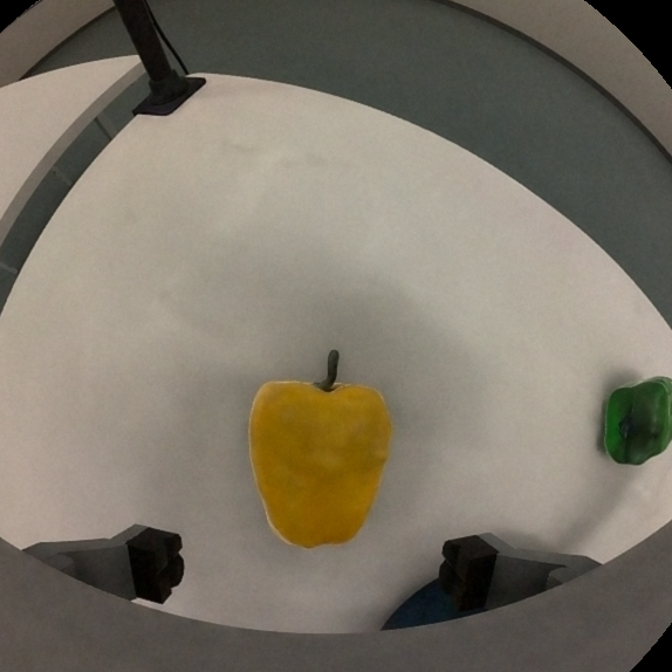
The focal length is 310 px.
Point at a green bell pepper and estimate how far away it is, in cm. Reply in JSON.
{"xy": [650, 413], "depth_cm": 12.9}
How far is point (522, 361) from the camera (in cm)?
19.8
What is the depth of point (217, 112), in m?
0.239
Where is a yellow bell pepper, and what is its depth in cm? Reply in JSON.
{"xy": [331, 441], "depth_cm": 12.5}
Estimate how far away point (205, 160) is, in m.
0.228
